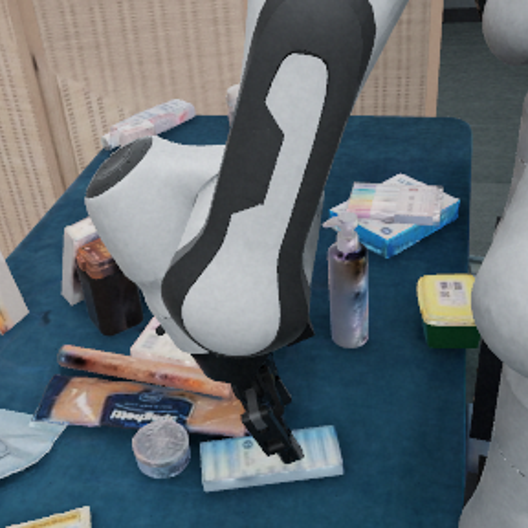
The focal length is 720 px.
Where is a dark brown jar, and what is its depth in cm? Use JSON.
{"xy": [121, 314], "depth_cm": 95.3}
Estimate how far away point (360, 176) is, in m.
1.245
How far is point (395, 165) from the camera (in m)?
1.262
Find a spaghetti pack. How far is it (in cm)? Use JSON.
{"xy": [96, 402], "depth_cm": 83.5}
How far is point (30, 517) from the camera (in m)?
0.739
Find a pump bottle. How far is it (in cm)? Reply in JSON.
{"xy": [351, 314], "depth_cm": 85.6}
